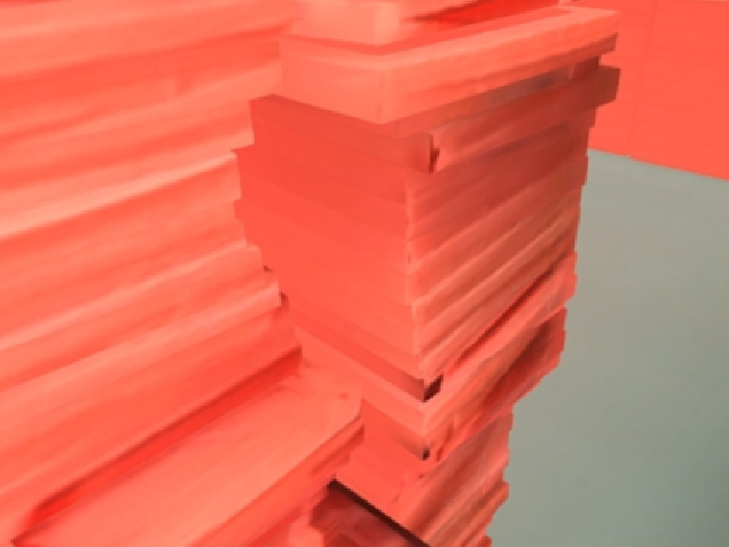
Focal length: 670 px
Question: Pixel x=432, y=540: more than 0.4 m from the lens or not? Return a boolean.
Answer: true

Question: How far off is pixel x=432, y=540 from pixel x=380, y=348? Round it.
Answer: around 0.29 m

Question: distance camera pixel x=364, y=282
Round it.
Answer: around 0.44 m

Question: Estimate how far from the lens pixel x=380, y=348 is. Round it.
Answer: around 0.49 m

